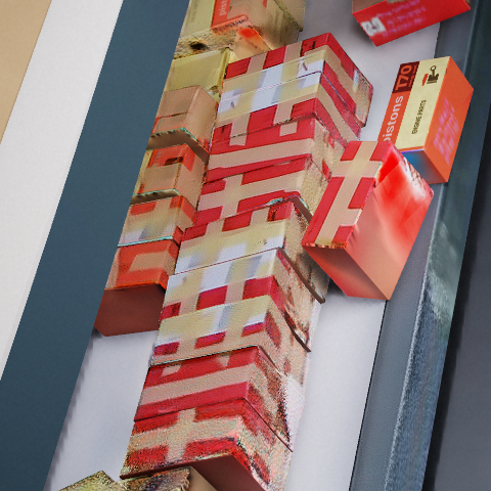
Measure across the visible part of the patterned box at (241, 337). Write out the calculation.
Physical size ≈ 14.4 cm
Endpoints: (160, 321), (304, 350)
Apparent size = √((304 − 160)² + (350 − 321)²) = 147 px
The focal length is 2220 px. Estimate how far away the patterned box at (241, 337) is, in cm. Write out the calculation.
Distance = focal length × physical size / apparent size = 2220 × 14.4 / 147 = 217.5 cm
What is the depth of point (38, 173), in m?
1.724
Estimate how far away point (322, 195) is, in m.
2.226
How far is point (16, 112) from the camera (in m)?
1.789
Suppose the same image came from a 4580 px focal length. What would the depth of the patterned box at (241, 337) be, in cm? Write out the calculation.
Distance = focal length × physical size / apparent size = 4580 × 14.4 / 147 = 448.7 cm
